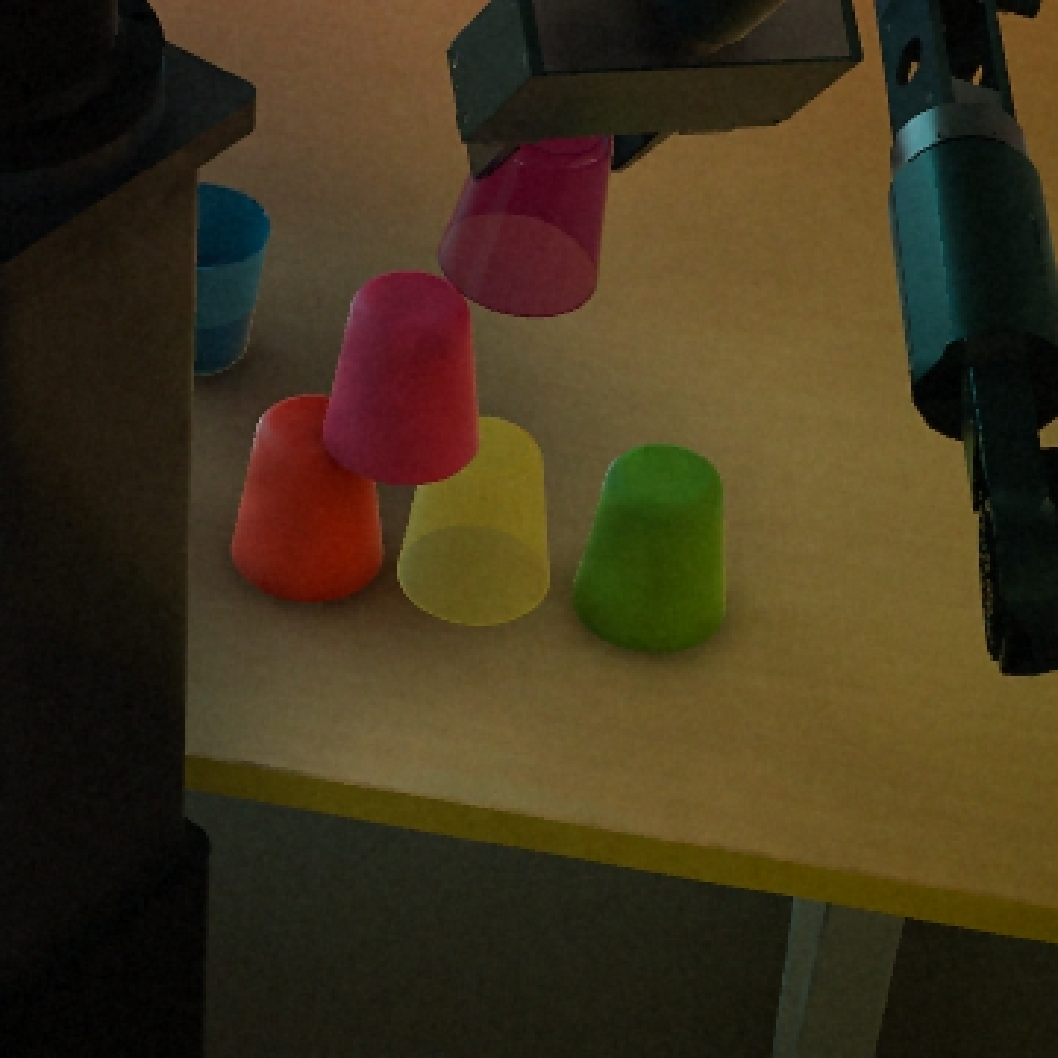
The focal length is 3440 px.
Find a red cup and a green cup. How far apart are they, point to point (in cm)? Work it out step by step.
Red cup: at (292, 512), depth: about 168.7 cm
Green cup: at (642, 559), depth: about 166.2 cm
Difference across the image: about 17.0 cm
Depth difference = 168.7 - 166.2 = 2.5 cm
Total distance = sqrt(difference across the image^2 + depth difference^2) = sqrt(17.0^2 + 2.5^2) = 17.2 cm
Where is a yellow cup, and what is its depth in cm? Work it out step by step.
Position in the image: (480, 571)
Opposite edges: (408, 521), (546, 521)
Span in pixels = 546 - 408 = 138 px
Real span: about 6.8 cm
Depth = focal length * real span / span in pixels = 3440 * 6.8 / 138 = 169.5 cm
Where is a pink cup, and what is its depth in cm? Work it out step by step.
Position in the image: (389, 351)
Opposite edges: (401, 270), (401, 484)
Span in pixels = 484 - 270 = 214 px
Real span: about 10.3 cm
Depth = focal length * real span / span in pixels = 3440 * 10.3 / 214 = 165.6 cm
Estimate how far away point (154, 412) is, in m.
1.310
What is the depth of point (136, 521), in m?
1.337
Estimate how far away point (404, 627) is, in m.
1.703
